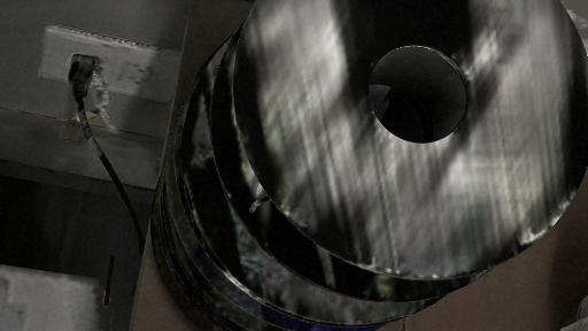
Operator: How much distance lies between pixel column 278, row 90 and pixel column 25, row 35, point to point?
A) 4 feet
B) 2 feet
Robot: B
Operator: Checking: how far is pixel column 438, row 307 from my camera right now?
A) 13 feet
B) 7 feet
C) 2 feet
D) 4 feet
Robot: D
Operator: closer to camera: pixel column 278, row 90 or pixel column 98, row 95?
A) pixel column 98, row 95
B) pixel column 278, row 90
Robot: B
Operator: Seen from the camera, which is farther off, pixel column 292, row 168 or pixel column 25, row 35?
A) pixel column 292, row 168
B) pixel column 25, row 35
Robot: B
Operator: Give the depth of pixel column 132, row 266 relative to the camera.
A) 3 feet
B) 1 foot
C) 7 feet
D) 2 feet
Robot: C
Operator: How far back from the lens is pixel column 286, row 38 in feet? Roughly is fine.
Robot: 3 feet
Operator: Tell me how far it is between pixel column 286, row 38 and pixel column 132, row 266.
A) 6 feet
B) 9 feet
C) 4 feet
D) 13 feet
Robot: C
